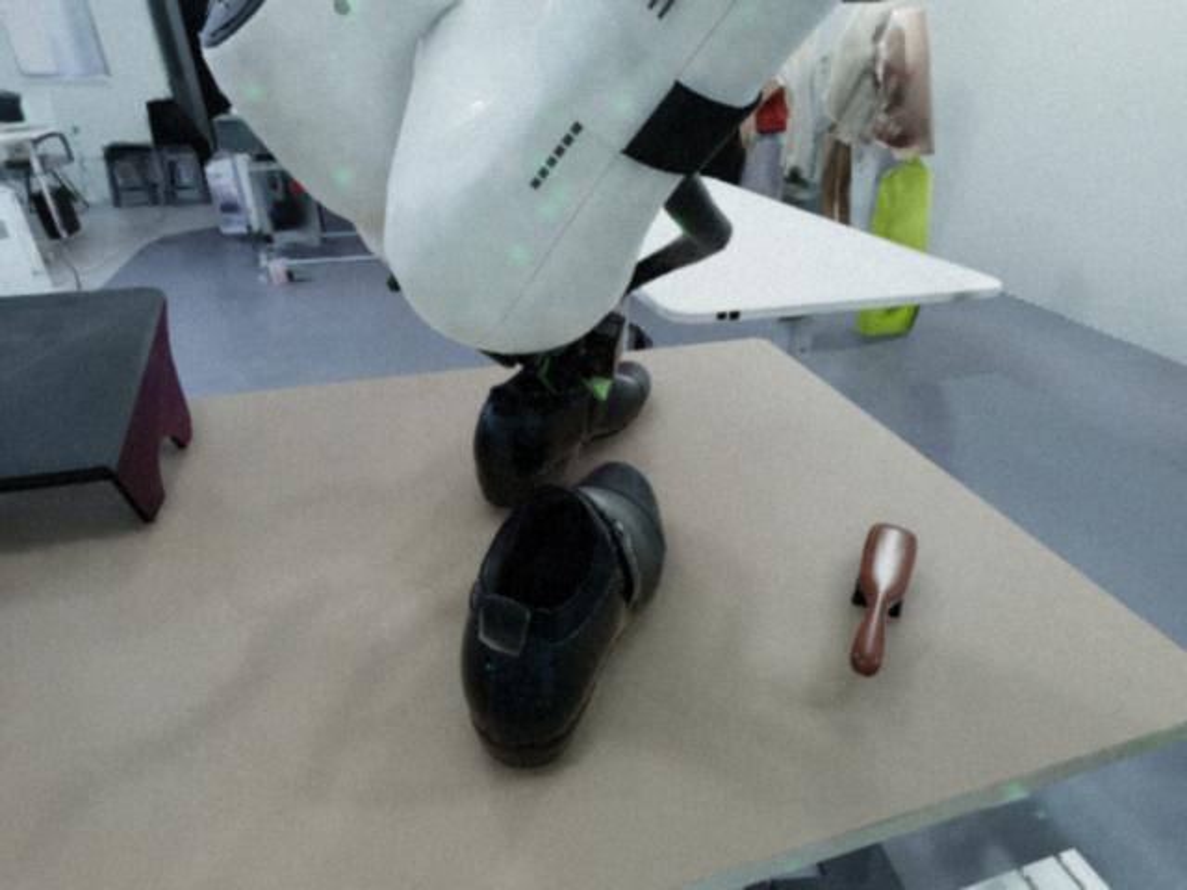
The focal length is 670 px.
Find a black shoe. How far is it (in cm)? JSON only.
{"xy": [581, 544], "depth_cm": 50.1}
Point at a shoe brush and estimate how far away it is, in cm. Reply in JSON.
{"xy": [876, 592], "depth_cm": 44.0}
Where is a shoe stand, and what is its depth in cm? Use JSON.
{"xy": [112, 388], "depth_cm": 55.2}
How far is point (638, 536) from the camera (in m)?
0.462
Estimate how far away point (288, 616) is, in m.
0.454
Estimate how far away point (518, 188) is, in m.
0.206
